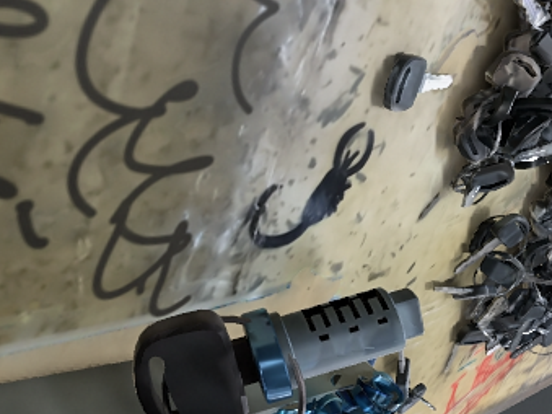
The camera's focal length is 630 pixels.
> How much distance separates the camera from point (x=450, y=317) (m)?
About 0.467 metres
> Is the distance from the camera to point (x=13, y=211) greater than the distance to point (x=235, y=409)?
Yes
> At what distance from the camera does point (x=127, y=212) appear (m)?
About 0.219 metres
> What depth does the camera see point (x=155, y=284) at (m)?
About 0.247 metres
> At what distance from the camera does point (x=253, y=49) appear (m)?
About 0.222 metres
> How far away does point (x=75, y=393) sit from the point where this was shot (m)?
About 0.227 metres
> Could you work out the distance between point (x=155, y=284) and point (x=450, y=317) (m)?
About 0.279 metres
